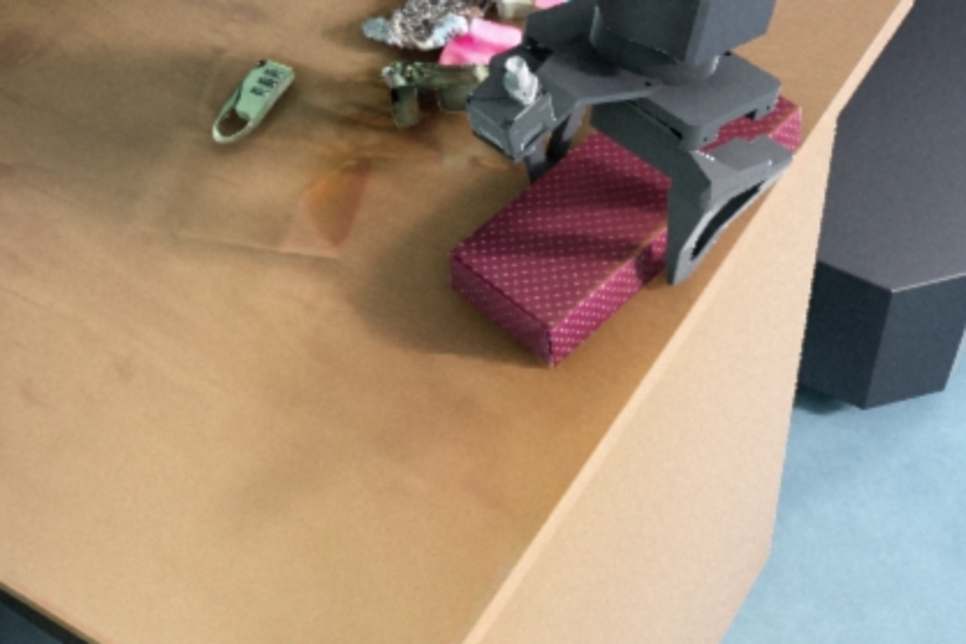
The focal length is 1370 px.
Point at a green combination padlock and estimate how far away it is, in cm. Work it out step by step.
Location: (255, 82)
Opposite edges: (218, 142), (279, 65)
Size in the image = √((279 - 218)² + (142 - 65)²) = 98 px
Real size ≈ 5.5 cm
Depth = focal length · real size / size in the image = 1370 · 5.5 / 98 = 76.9 cm
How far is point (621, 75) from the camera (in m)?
0.577
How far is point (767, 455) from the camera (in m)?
1.114
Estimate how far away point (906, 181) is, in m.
1.292
